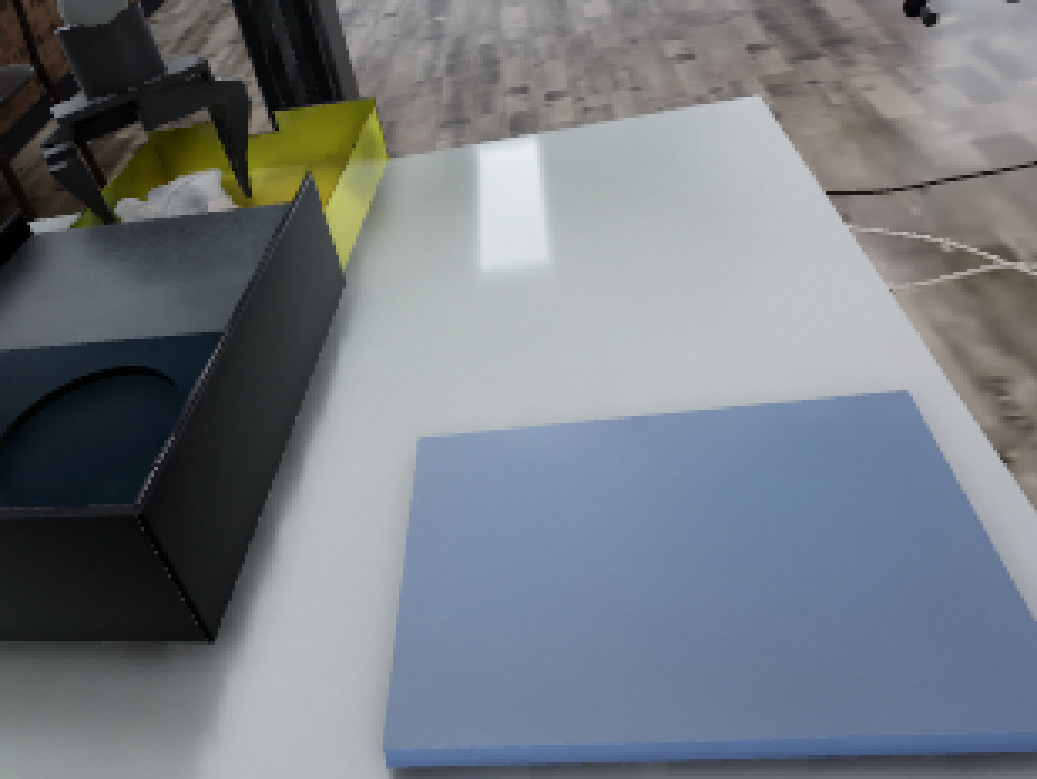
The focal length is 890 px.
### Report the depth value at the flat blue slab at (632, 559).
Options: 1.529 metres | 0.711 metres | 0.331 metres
0.331 metres

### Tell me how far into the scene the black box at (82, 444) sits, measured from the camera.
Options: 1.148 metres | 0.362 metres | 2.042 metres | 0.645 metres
0.362 metres

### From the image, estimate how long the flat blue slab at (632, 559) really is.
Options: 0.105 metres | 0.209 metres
0.209 metres

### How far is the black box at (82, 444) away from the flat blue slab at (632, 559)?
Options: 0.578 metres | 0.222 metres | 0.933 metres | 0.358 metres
0.222 metres

